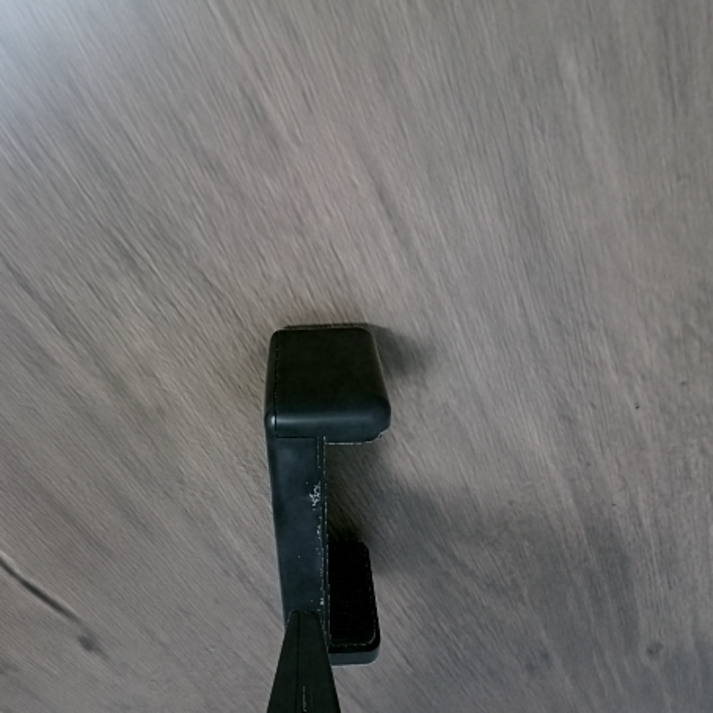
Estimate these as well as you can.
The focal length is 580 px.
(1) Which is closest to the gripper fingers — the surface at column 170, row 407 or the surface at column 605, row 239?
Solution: Looks like the surface at column 170, row 407.
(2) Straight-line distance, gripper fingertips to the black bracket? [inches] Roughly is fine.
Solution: Close to 2 in.
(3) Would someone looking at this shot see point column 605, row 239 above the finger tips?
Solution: Yes.
